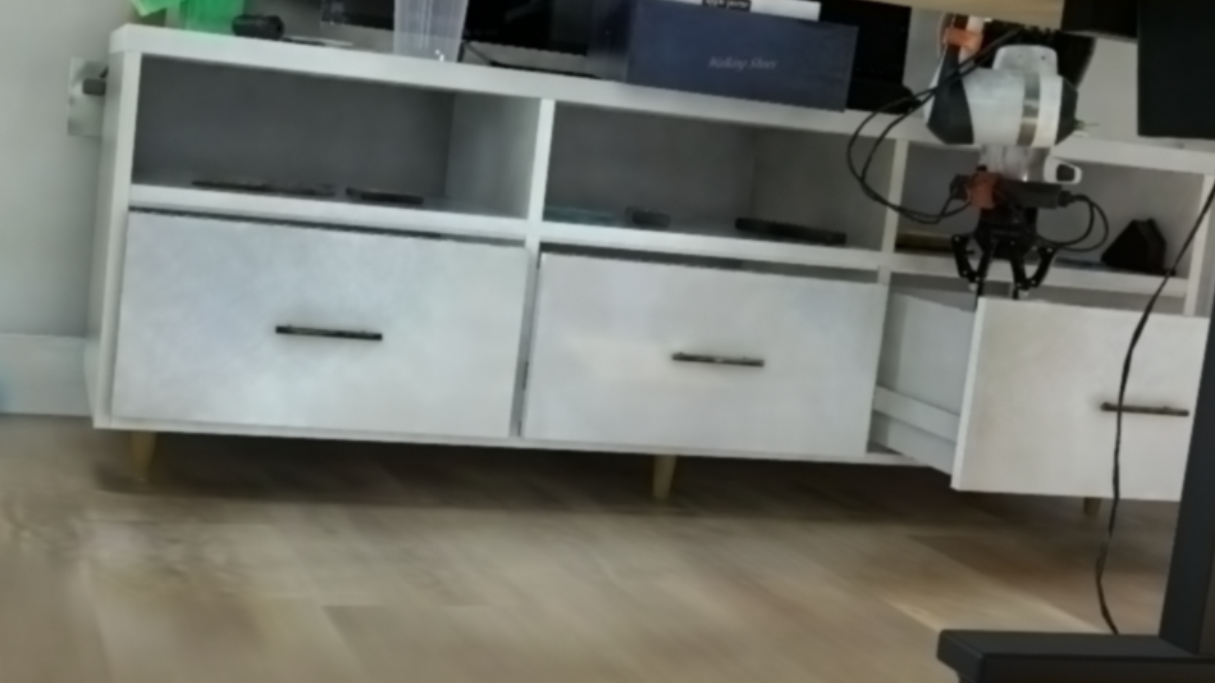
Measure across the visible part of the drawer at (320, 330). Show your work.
Real size ≈ 25.7 cm
Edge pixels: (312, 426), (329, 228)
Size in the image = √((329 - 312)² + (426 - 228)²) = 199 px
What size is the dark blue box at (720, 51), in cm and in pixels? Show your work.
Real size ≈ 37.9 cm
Edge pixels: (590, 33), (852, 70)
Size in the image = √((852 - 590)² + (70 - 33)²) = 265 px
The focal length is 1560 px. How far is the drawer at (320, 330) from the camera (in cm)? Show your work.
Distance = focal length · real size / size in the image = 1560 · 25.7 / 199 = 201.5 cm
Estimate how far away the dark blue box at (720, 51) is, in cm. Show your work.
Distance = focal length · real size / size in the image = 1560 · 37.9 / 265 = 223.1 cm
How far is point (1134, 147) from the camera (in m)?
2.341
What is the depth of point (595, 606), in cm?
172.2
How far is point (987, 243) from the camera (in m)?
2.097
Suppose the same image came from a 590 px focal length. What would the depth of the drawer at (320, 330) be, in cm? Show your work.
Distance = focal length · real size / size in the image = 590 · 25.7 / 199 = 76.2 cm
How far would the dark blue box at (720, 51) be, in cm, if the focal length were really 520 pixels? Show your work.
Distance = focal length · real size / size in the image = 520 · 37.9 / 265 = 74.4 cm
